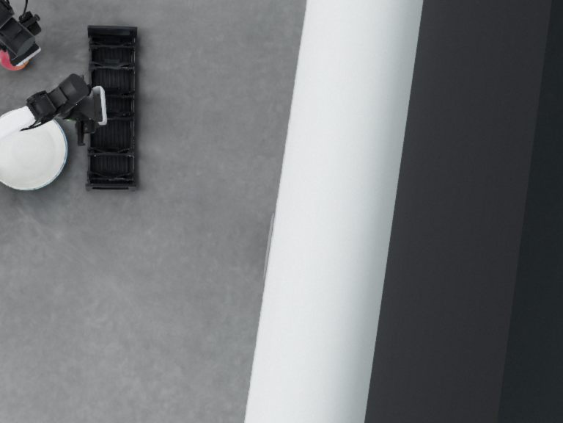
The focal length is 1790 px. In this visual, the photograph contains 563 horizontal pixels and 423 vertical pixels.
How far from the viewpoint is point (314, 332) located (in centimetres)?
307.6

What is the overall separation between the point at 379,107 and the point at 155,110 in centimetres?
184.0

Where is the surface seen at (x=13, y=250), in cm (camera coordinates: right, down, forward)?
(-65.3, 9.6, 435.9)

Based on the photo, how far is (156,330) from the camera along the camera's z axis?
436.8 cm

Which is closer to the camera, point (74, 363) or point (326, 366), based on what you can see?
point (326, 366)

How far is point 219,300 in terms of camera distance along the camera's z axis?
14.408 feet

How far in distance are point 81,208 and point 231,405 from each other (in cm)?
60.7

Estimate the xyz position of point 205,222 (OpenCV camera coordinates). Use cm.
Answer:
(-18.7, 2.8, 441.1)

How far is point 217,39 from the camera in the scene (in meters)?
4.470

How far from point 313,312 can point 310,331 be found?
0.034 metres

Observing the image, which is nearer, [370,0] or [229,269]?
[370,0]

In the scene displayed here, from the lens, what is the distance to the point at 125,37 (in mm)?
4431

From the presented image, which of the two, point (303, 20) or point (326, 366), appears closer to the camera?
point (326, 366)

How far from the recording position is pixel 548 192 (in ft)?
17.300

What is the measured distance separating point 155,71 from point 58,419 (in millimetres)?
888

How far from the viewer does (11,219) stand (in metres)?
4.368

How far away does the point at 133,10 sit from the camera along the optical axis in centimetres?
445.9

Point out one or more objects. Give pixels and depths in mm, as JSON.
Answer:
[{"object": "black dish rack", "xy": [113, 165], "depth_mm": 4398}]
